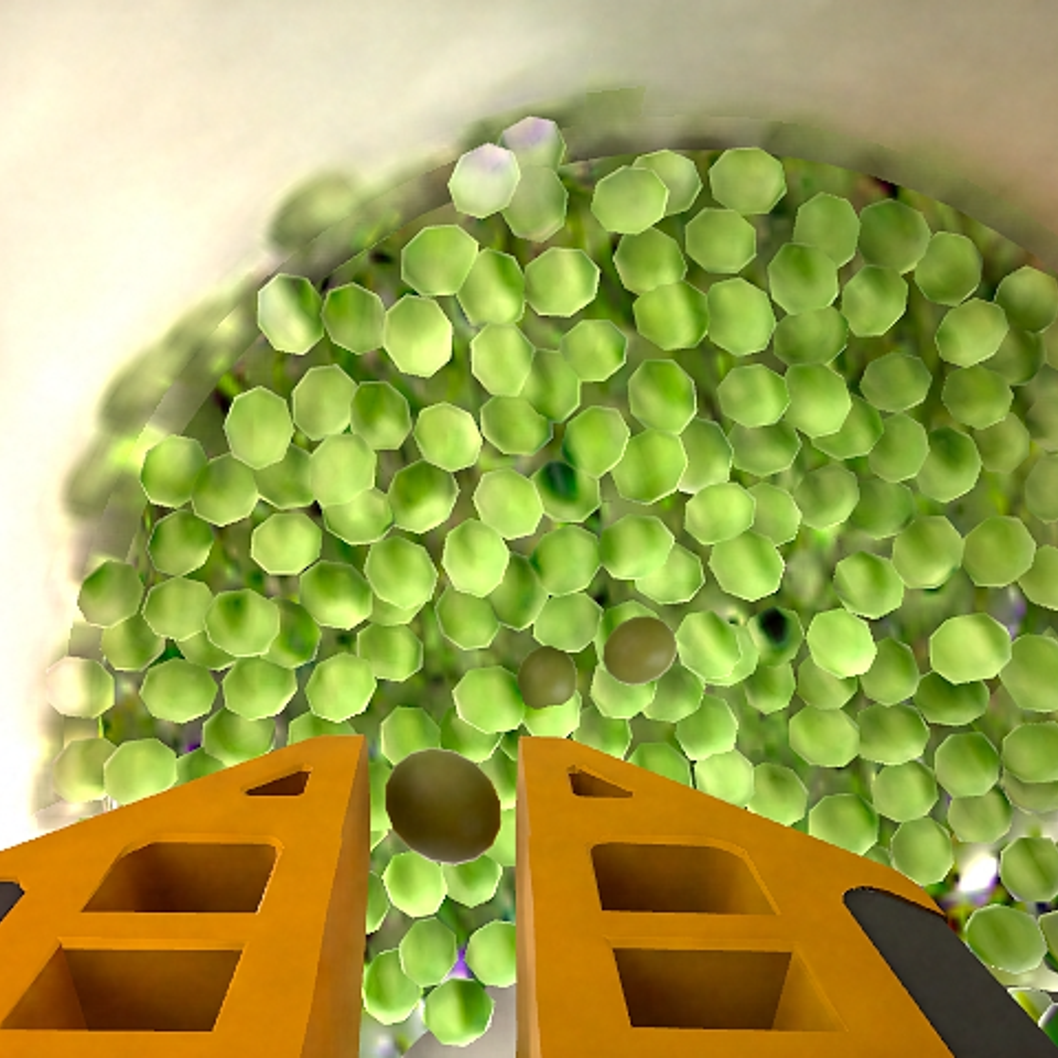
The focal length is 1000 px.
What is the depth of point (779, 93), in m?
0.149
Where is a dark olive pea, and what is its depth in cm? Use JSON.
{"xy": [430, 805], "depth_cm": 8.9}
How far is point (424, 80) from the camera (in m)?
0.133
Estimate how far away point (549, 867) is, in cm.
6.7
